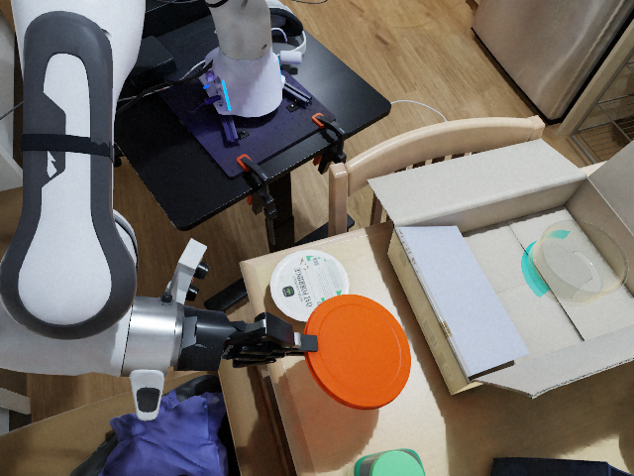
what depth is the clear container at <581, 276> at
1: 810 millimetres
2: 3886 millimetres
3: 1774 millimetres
1

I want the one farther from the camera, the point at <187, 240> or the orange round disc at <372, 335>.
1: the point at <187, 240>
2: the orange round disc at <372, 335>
1

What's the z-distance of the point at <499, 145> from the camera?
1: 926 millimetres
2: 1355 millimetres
1

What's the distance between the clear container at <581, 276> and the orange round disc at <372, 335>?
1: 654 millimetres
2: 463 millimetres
2

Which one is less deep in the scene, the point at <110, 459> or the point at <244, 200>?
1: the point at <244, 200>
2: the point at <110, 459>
2

